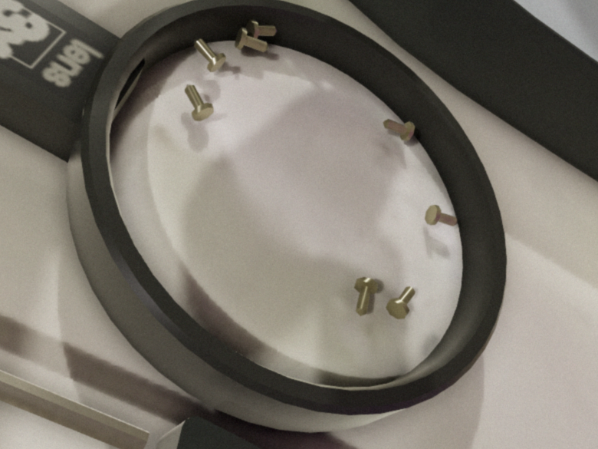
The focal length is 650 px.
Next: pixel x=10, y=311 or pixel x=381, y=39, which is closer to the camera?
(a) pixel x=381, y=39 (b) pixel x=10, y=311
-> (b)
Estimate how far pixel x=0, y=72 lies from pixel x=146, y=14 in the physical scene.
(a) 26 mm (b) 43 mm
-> (b)
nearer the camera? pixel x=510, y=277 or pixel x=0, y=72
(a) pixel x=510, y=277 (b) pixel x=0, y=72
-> (b)
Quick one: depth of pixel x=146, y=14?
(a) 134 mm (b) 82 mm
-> (a)
